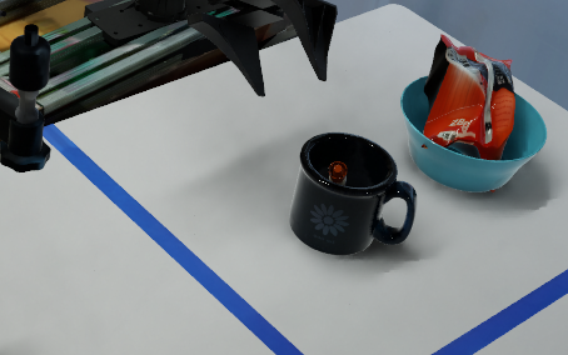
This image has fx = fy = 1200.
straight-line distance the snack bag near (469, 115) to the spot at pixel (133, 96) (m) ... 0.40
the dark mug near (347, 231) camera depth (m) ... 1.26
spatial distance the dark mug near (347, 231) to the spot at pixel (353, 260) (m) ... 0.04
